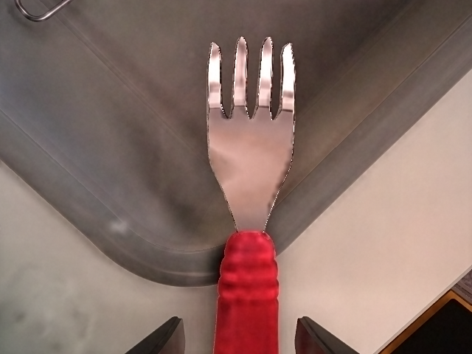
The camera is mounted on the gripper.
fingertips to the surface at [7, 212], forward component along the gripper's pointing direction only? About 3cm
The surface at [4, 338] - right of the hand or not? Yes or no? No
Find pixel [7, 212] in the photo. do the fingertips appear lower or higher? Lower
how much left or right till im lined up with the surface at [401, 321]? 5cm right
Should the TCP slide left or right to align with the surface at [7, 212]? Left
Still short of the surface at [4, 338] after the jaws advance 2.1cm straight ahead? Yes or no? No
